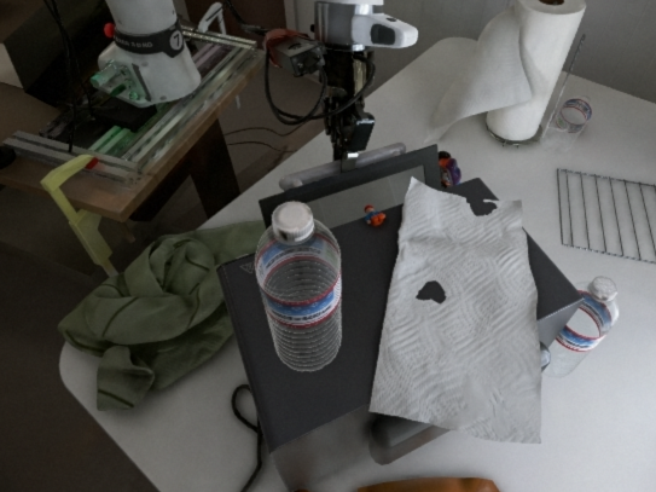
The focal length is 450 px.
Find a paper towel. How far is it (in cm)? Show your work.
Location: (450, 358)
Opposite edges: (388, 298), (536, 322)
Span in pixels = √((536 - 388)² + (322 - 298)²) = 150 px
True span ≈ 15.1 cm
Depth = focal length · true span / span in pixels = 450 · 15.1 / 150 = 45.3 cm
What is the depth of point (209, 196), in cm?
114.5
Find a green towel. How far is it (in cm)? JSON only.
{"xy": [158, 320], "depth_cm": 59.8}
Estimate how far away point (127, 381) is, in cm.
57.3
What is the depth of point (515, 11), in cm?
81.0
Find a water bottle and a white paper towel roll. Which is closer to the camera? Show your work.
Water bottle: pixel (295, 312), depth ≈ 33.1 cm
White paper towel roll: pixel (518, 91), depth ≈ 86.1 cm
Comparison: 33.1 < 86.1
Closer: water bottle
